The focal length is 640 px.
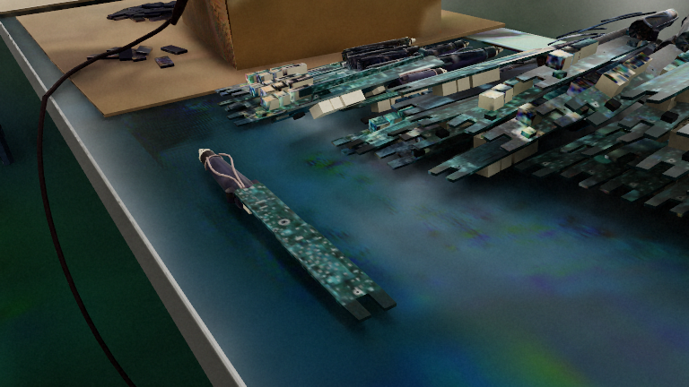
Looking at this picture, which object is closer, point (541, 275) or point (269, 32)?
point (541, 275)

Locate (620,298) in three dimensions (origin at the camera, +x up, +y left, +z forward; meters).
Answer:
(-0.033, -0.086, 0.199)

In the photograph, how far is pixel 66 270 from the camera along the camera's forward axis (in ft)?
1.34

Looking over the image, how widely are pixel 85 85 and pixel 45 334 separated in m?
1.12

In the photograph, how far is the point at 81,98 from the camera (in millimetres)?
430

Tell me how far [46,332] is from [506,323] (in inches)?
55.64

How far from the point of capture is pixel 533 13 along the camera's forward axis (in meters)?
0.57

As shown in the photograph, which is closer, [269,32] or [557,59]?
[557,59]

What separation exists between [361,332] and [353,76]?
0.22 metres

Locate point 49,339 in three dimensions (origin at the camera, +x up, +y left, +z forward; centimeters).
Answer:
(-31.4, 63.1, 136.9)

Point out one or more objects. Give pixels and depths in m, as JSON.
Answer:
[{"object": "circuit board", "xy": [317, 88], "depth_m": 0.368}, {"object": "dark cable", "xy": [77, 67], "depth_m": 0.476}]

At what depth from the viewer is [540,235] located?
0.23 metres

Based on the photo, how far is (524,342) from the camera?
0.18 m

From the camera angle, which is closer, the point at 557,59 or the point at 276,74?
the point at 557,59

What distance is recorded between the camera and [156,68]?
0.47 meters

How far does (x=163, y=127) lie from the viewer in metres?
0.37

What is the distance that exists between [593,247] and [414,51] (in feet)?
0.79

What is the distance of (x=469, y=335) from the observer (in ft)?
0.62
